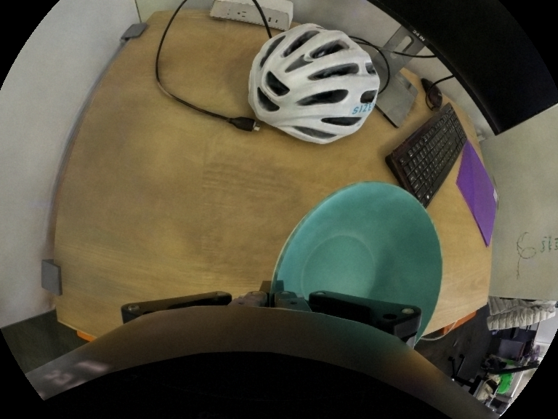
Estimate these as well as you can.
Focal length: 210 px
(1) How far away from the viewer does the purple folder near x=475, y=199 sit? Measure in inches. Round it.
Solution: 17in
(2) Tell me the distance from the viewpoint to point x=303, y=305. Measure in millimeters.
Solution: 76mm
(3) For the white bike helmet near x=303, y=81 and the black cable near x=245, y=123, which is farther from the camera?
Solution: the black cable
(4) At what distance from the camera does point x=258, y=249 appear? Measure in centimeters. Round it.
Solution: 28cm
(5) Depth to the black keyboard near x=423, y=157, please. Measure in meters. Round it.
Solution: 0.36m
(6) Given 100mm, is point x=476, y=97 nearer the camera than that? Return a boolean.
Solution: false
